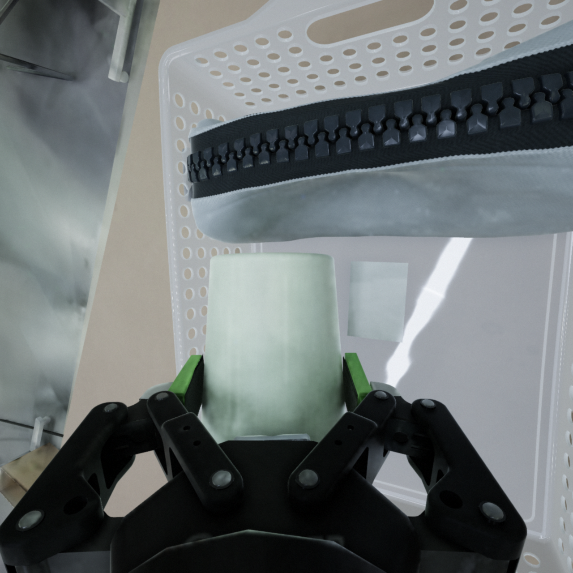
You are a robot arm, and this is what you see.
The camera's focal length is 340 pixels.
Which one is deeper in the image, pixel (85,264) or the grey pencil case at (391,170)?
pixel (85,264)
Please tell me whether pixel (357,399) or pixel (132,337) is farther from the camera.
pixel (132,337)
What's the distance to pixel (239,309) from the camera position in metres?
0.153 m
How far into the scene is pixel (458,194), counting from the camera in metres?
0.145 m
what is distance of pixel (442,567) to the camera
(in metres)
0.093 m
Depth reading at pixel (134,314) in metres?
0.315 m
